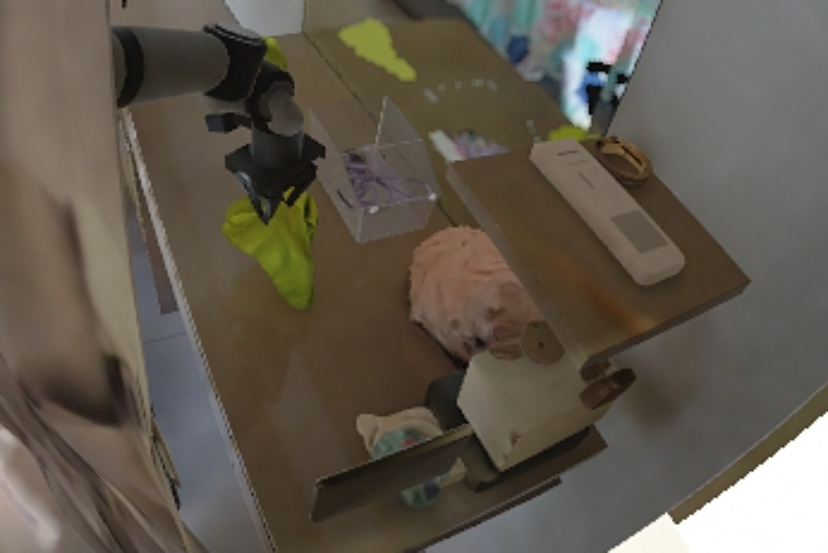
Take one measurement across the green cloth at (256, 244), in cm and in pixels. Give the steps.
Physical size: about 9.6 cm
Edge pixels: (229, 243), (308, 248)
Size in the image = sqrt((308 - 229)^2 + (248 - 243)^2) = 79 px
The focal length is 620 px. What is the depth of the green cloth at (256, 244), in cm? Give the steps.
Distance = focal length * physical size / size in the image = 620 * 9.6 / 79 = 75.3 cm
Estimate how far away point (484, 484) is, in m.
0.62
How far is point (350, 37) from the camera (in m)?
1.06
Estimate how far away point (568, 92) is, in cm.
60.9
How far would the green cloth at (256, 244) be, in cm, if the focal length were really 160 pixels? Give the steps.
Distance = focal length * physical size / size in the image = 160 * 9.6 / 79 = 19.4 cm
